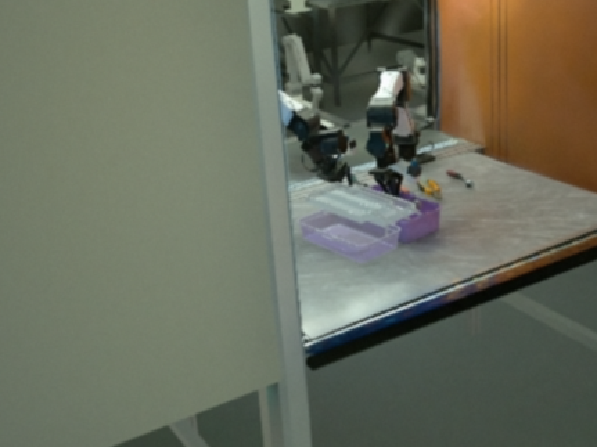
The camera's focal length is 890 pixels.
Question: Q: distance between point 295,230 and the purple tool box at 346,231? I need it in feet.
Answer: Around 0.5 feet.

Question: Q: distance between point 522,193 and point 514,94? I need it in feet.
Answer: Around 1.3 feet.

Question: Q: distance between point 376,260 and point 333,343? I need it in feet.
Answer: Around 1.2 feet.

